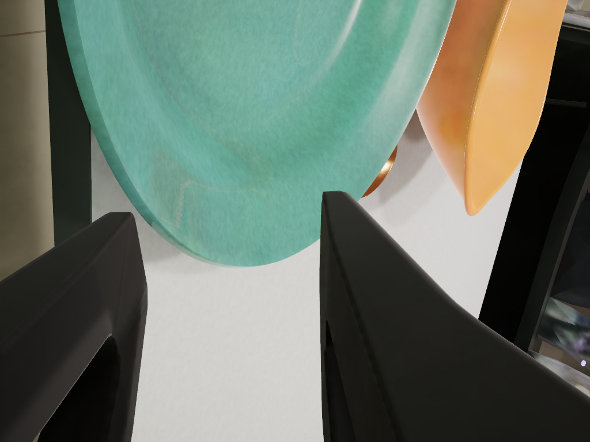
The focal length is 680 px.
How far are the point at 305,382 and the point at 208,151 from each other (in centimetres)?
24.1

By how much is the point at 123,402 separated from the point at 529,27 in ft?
1.545

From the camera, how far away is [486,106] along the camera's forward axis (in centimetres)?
48.6

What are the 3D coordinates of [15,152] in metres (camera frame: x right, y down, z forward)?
(-0.459, -0.112, 1.115)

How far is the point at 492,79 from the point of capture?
0.486 metres

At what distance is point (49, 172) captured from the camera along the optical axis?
1.193m

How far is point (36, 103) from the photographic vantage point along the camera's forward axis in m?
1.120

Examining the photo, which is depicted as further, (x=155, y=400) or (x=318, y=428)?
(x=318, y=428)

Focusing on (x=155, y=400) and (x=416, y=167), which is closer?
(x=155, y=400)

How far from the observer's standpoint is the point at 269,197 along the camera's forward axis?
0.825 ft

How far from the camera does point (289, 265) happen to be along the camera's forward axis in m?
0.350

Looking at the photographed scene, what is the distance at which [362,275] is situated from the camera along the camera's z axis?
0.051 meters

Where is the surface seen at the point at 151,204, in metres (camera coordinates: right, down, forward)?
(-0.037, -0.004, 0.174)

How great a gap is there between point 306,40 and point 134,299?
0.217m

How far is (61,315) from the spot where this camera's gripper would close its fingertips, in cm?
2.9

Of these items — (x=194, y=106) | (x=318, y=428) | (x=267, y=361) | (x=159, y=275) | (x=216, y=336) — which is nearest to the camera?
(x=194, y=106)

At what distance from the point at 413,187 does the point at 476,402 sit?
47.1 centimetres

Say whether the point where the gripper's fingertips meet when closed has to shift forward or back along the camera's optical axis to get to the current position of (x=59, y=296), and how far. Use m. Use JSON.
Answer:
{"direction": "back", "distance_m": 0.027}

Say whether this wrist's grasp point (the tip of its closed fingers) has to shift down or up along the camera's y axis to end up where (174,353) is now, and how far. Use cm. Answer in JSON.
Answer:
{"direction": "down", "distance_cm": 5.2}

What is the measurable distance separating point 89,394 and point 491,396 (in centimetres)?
4.9

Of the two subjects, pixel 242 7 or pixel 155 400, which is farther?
pixel 155 400

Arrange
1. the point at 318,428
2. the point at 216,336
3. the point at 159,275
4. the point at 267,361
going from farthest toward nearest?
the point at 318,428 > the point at 267,361 > the point at 216,336 > the point at 159,275

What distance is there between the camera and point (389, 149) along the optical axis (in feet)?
1.035

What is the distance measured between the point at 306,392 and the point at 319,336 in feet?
0.134

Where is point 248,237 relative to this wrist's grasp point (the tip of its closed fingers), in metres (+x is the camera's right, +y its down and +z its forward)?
(-0.008, 0.003, 0.151)

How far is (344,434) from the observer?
0.066m

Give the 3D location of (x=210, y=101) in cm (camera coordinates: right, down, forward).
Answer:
(-2.9, -4.1, 23.4)
